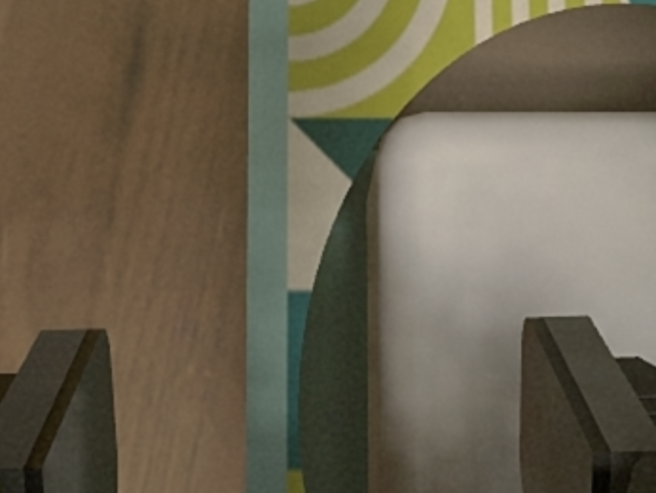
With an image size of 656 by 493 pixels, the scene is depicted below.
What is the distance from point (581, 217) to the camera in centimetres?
22.7

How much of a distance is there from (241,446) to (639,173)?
0.174 metres

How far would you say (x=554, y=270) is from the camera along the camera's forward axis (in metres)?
0.226

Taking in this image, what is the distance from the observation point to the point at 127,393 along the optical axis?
37.4 centimetres

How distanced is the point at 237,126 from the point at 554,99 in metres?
0.145

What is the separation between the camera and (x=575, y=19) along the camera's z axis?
208mm

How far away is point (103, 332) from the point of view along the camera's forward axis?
0.503ft

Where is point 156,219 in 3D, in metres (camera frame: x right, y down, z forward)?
(-0.046, -0.007, 0.381)

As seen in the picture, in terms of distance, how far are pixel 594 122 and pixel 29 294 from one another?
0.637ft

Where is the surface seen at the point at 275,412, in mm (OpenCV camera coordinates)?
(-6, 19, 163)

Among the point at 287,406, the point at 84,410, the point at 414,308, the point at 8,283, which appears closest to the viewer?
the point at 84,410

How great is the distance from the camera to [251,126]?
0.549ft

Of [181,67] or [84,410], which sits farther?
[181,67]

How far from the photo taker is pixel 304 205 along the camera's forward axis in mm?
166

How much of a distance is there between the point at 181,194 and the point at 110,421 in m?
0.228

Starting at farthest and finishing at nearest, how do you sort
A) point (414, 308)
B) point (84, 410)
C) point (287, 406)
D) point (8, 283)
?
point (8, 283) > point (414, 308) > point (287, 406) > point (84, 410)

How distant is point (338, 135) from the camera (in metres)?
0.167

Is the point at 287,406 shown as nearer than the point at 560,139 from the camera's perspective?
Yes

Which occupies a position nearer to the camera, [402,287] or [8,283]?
[402,287]

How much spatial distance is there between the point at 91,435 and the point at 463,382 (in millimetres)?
90

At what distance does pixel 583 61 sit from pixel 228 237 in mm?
167

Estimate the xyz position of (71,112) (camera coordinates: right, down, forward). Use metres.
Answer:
(-0.070, -0.036, 0.385)

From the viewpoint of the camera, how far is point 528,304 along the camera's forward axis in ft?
0.739
